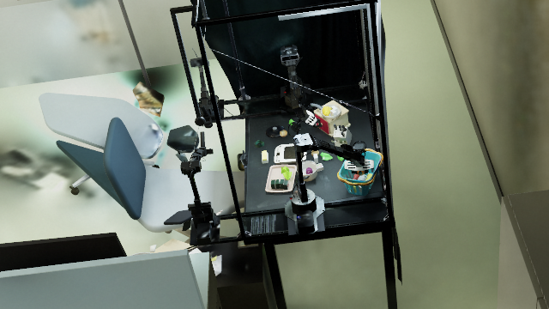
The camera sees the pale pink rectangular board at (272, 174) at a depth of 4.7 m.
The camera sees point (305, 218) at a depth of 4.3 m.
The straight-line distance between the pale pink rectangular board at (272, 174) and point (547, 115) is 1.5 m.
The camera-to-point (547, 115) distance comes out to 4.0 m.
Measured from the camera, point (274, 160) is 4.8 m away.
